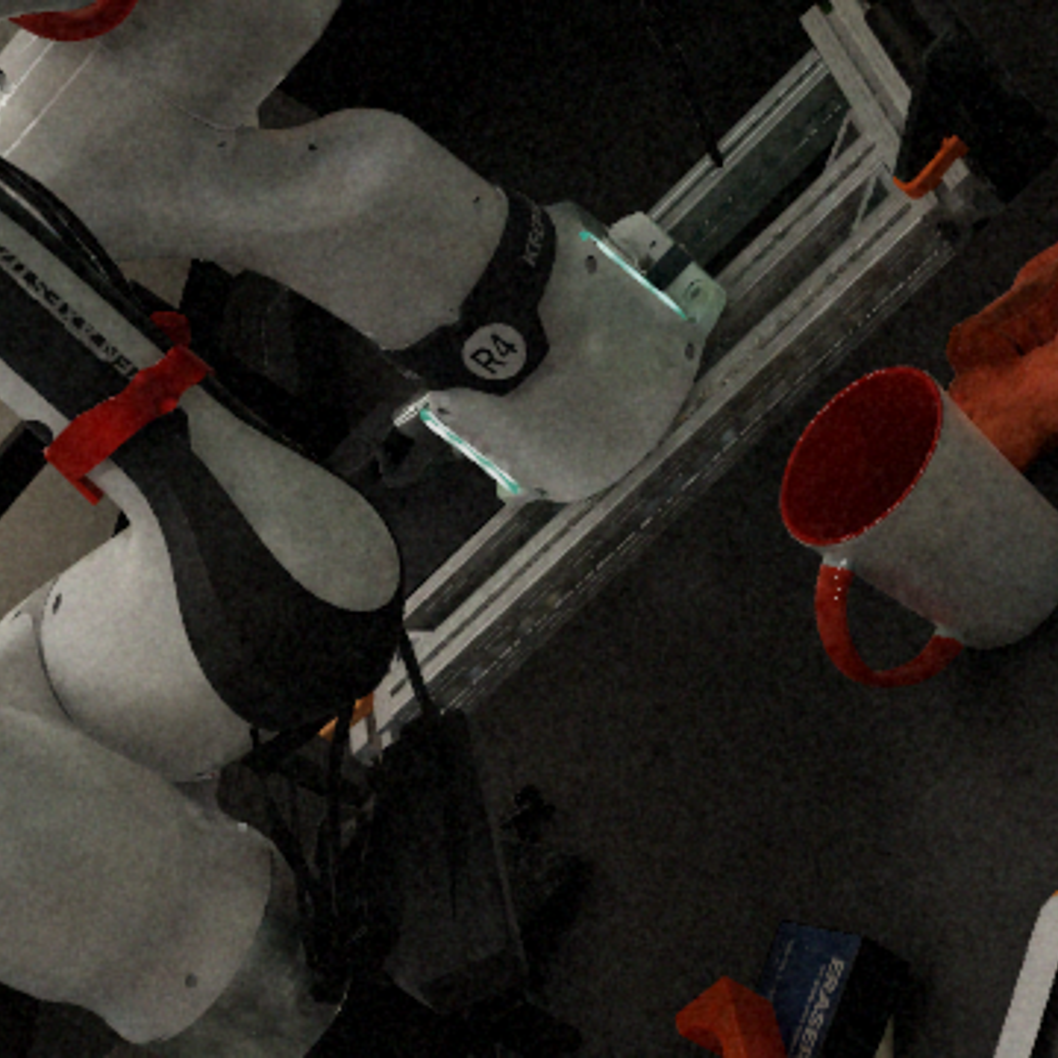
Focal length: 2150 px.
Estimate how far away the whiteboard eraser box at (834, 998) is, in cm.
91.0
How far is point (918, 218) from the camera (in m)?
1.161
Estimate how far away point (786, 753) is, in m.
1.018
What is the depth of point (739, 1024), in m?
0.842
